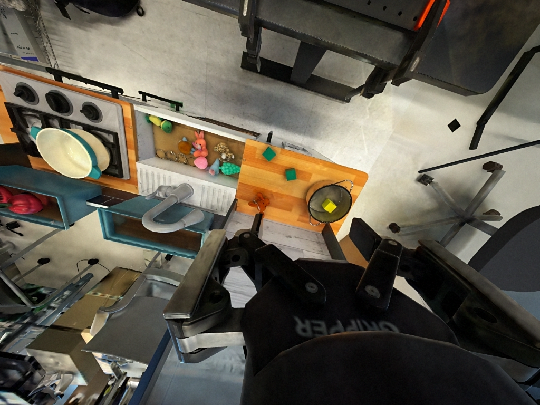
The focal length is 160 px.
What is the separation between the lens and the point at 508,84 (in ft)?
2.667

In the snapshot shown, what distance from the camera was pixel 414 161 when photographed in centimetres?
102.4

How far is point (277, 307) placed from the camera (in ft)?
0.218

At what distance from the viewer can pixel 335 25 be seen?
25.5 cm

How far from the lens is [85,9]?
2.496 ft

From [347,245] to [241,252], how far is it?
1.316m

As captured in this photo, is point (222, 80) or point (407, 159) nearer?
point (222, 80)

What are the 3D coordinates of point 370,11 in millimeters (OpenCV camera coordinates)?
(152, -288, 240)

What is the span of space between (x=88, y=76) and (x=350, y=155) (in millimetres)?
1579

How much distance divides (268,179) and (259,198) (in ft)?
0.220

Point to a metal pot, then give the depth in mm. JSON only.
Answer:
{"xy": [324, 186], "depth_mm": 449}

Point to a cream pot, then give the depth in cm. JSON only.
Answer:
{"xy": [86, 160], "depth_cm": 46.1}

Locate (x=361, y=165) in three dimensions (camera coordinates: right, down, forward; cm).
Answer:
(60.2, -24.5, 104.4)

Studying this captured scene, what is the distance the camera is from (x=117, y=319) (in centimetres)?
75.0

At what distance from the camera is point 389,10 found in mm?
239

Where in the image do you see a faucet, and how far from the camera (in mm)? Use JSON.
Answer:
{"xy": [199, 215], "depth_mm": 409}

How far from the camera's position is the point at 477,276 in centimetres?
7.5

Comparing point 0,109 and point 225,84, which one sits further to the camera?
point 225,84

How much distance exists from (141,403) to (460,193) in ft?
5.788

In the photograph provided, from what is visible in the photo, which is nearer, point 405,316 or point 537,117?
point 405,316
